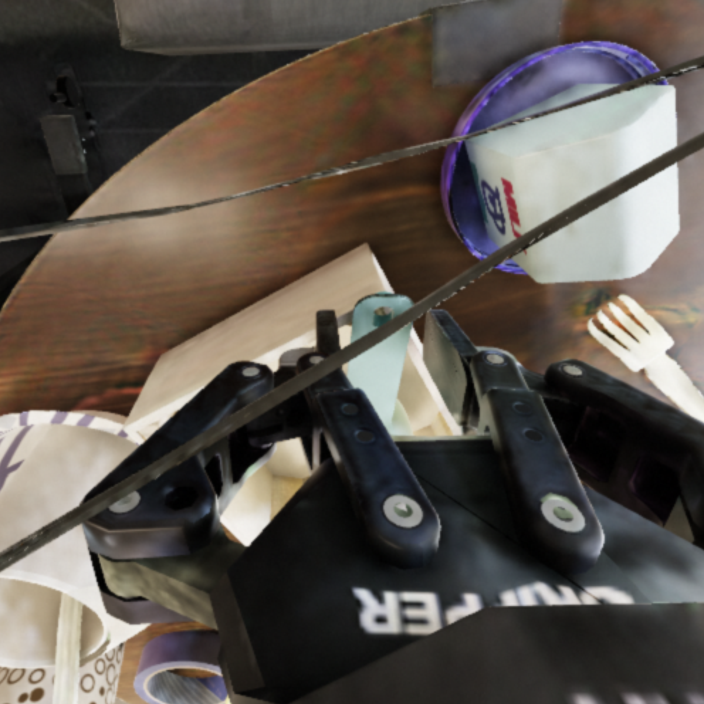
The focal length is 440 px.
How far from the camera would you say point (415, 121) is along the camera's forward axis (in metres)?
0.192

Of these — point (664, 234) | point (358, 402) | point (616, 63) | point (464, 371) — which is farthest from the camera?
point (616, 63)

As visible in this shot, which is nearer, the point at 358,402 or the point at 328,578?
the point at 328,578

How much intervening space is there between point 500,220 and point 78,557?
0.777 ft

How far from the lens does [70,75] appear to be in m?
0.995

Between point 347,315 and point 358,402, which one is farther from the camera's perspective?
point 347,315

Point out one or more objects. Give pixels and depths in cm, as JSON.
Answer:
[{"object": "white fork", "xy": [653, 358], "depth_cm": 26.7}]

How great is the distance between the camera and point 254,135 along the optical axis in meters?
0.186

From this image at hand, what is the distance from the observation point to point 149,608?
0.081 metres

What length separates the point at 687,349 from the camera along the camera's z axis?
0.279m

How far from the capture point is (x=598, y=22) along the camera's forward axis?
0.593ft

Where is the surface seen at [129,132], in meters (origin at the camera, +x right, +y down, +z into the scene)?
(-0.600, -0.592, 1.083)

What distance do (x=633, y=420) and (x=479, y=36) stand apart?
0.522 ft

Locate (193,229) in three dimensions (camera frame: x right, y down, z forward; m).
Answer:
(-0.079, -0.061, 0.205)

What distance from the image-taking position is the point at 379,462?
0.082 metres

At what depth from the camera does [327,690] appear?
1.71 inches

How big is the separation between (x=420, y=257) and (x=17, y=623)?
0.920 feet

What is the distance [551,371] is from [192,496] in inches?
3.80
